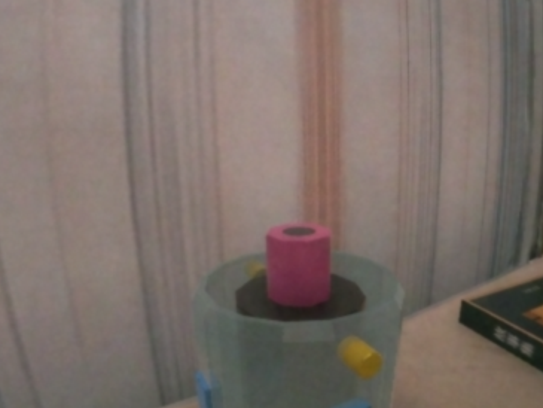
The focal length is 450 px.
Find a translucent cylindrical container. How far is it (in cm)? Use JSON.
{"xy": [267, 380], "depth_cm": 9.2}
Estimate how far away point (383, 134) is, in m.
0.302
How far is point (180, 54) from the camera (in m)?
0.214
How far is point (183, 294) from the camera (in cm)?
25.0
